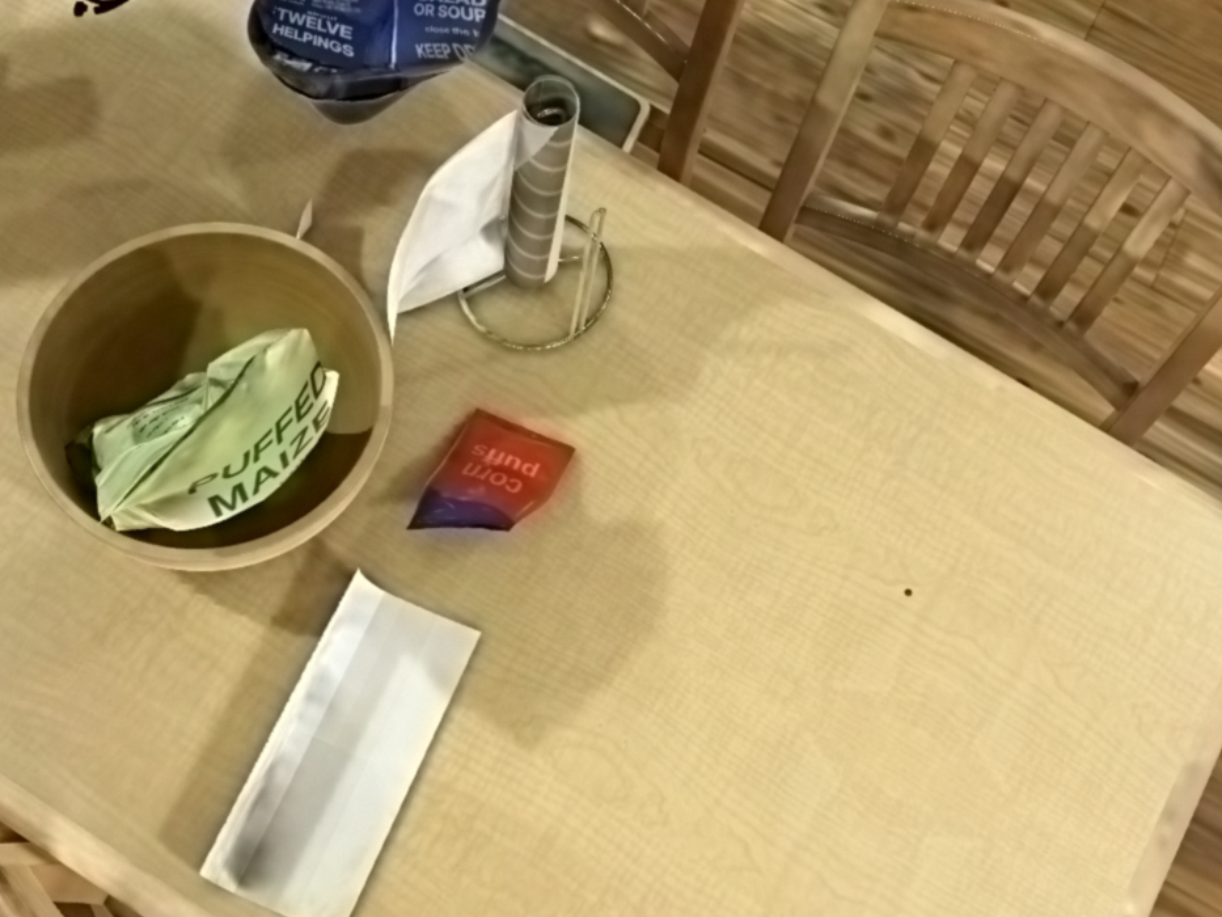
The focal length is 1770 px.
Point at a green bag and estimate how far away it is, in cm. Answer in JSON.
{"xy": [219, 410], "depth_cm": 111.6}
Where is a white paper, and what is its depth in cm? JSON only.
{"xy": [321, 777], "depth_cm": 135.0}
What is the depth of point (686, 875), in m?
1.356
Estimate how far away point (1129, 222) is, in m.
2.587
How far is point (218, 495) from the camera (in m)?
1.207
